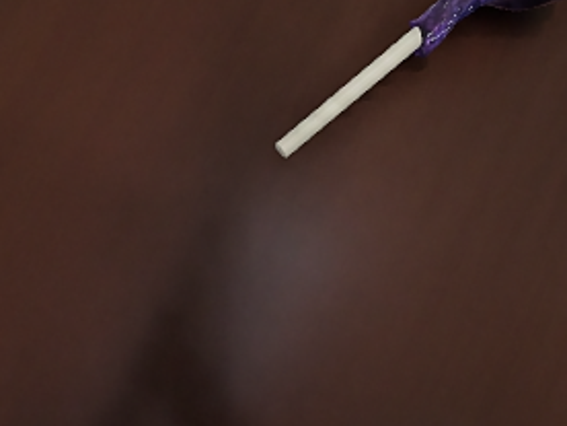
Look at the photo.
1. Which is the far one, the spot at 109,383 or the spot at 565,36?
The spot at 565,36.
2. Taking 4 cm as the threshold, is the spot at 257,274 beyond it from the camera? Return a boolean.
True
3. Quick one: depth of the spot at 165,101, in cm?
About 10.1 cm.
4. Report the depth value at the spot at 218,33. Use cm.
About 10.8 cm.
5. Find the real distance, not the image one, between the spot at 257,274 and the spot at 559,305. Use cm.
About 6.2 cm.
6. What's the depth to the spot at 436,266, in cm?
About 9.9 cm.
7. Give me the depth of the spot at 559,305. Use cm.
About 10.0 cm.
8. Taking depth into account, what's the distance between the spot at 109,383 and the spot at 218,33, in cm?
About 7.9 cm.
